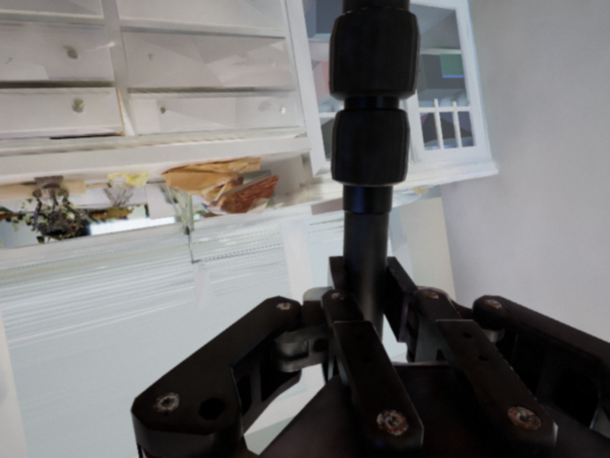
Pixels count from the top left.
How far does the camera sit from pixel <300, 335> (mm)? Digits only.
118

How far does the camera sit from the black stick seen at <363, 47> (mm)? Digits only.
128

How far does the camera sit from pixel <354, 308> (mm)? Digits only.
118

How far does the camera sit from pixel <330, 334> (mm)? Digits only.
107

